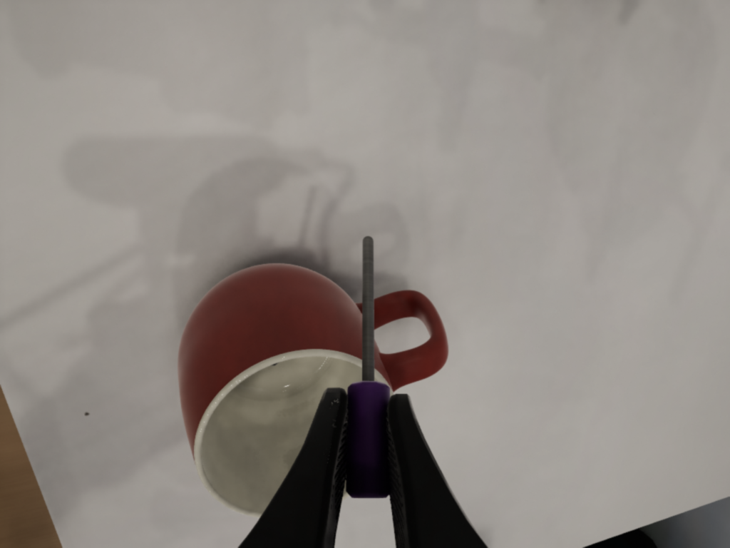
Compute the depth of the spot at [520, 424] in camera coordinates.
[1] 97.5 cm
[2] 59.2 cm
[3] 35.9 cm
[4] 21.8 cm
[3] 35.9 cm
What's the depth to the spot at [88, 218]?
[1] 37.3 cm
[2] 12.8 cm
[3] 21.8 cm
[3] 21.8 cm
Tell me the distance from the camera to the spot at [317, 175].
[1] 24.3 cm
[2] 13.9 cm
[1] 24.3 cm
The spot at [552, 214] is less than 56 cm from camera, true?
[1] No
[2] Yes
[2] Yes
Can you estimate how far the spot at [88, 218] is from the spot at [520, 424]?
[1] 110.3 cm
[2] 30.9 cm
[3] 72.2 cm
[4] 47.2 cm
[2] 30.9 cm
